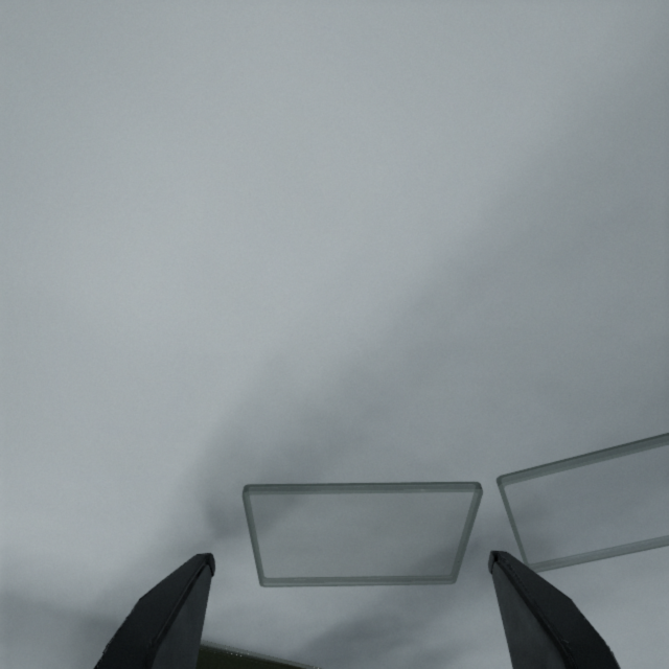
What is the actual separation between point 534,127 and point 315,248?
0.032 m

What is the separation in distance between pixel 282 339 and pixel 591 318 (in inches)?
1.96

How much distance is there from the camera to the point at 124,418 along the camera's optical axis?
3.29 inches

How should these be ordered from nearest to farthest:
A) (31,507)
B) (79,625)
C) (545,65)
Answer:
(545,65) → (31,507) → (79,625)

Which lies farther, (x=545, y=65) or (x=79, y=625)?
(x=79, y=625)

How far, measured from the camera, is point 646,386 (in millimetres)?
80

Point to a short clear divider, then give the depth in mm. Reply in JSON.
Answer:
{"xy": [430, 513], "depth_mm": 99}

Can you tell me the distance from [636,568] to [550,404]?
0.233 feet

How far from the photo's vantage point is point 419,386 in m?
0.080

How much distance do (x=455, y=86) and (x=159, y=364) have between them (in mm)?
60

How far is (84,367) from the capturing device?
7.6cm

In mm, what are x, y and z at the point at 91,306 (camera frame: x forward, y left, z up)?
(70, 38, 4)

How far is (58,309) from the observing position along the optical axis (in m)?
0.070

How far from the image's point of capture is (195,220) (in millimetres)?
62

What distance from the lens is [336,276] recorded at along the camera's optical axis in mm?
67

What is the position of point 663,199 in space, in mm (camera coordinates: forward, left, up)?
(61, -45, 18)

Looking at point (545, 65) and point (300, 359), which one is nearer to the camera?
point (545, 65)

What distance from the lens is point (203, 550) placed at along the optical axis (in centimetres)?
11.0
